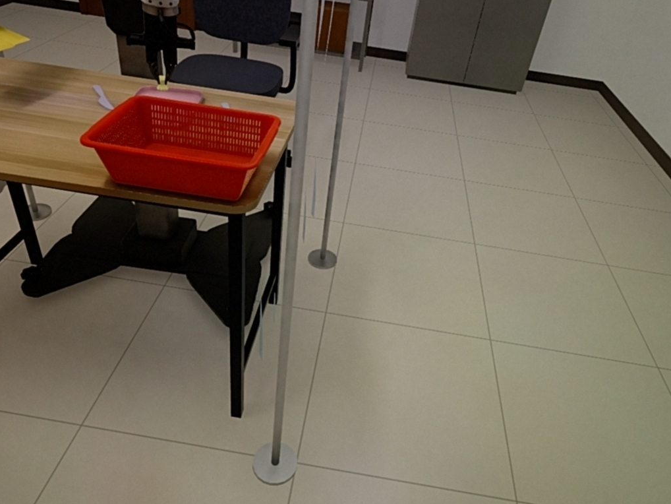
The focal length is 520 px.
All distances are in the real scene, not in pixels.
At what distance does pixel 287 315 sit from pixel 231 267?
20.4 cm

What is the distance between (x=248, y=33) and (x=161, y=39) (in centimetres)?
144.3

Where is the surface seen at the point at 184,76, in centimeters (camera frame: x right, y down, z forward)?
(-66.3, -76.5, 228.8)

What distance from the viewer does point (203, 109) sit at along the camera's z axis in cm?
116.5

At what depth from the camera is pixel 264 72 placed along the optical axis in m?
2.443

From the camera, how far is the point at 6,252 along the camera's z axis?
1745mm

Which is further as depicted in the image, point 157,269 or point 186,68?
point 186,68

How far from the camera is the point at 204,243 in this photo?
6.739 ft

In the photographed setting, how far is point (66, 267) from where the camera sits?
6.107ft

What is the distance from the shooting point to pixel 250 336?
5.094 feet

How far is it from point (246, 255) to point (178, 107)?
920mm

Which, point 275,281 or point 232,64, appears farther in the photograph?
point 232,64

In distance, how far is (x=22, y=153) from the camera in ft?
3.667

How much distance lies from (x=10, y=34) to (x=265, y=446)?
1.216 m

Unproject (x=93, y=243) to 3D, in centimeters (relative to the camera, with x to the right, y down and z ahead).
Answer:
(-91.7, -3.1, 197.8)

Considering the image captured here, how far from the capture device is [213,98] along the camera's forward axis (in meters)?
1.469

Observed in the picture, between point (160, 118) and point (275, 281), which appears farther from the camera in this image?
point (275, 281)
